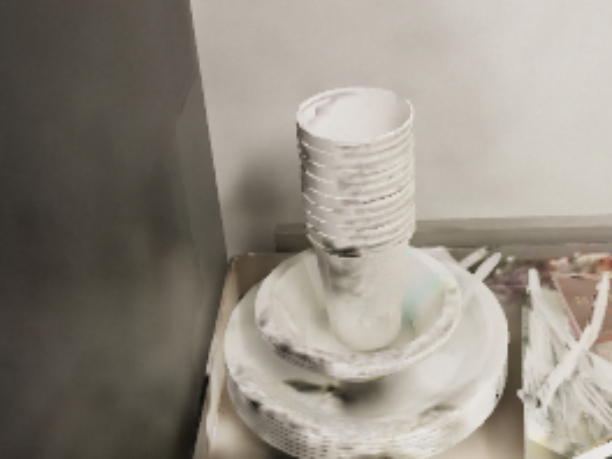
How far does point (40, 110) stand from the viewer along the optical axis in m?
0.45

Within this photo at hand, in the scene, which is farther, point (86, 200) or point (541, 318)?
point (541, 318)

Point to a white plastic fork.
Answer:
[589,332]

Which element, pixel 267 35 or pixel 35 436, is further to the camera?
pixel 267 35

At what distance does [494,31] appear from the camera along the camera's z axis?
0.79m

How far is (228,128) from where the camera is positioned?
0.86 meters

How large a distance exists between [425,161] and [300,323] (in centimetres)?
18.5

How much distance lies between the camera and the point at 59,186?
0.47 m

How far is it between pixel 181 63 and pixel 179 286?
0.17m

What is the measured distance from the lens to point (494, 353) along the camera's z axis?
757 millimetres

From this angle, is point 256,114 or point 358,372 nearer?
point 358,372

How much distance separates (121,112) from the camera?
574 mm

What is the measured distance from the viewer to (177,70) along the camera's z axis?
0.72 metres

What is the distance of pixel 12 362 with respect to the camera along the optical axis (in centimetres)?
41.2

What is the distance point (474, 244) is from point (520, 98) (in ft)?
0.46

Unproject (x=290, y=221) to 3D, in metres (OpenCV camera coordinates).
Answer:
(-0.014, -0.008, 0.905)

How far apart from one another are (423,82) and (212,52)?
178 millimetres

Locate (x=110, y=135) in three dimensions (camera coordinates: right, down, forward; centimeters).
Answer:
(-10.9, -5.2, 55.0)
